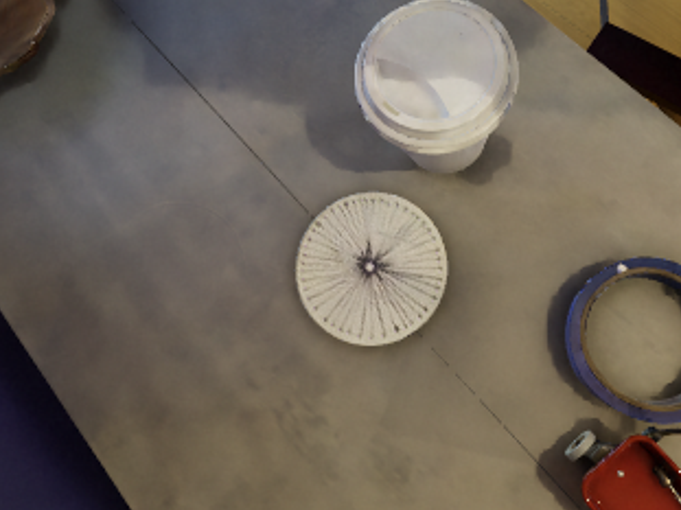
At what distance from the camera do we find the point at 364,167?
44.2cm

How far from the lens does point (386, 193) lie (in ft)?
1.401

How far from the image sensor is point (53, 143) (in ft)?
1.649

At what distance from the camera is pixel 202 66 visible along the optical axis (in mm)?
483

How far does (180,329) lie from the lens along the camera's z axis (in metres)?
0.457

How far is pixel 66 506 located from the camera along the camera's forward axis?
1.467ft

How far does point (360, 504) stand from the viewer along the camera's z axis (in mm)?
414

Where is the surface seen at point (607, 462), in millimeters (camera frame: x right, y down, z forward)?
(146, 108, 344)

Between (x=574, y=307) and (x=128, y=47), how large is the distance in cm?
39.6

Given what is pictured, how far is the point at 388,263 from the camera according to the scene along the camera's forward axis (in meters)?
0.420

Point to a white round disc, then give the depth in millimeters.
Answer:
(351, 287), 423 millimeters

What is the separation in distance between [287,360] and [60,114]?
0.903ft

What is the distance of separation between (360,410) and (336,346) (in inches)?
1.71

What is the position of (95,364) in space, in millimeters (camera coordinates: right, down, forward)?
(-174, 73, 468)
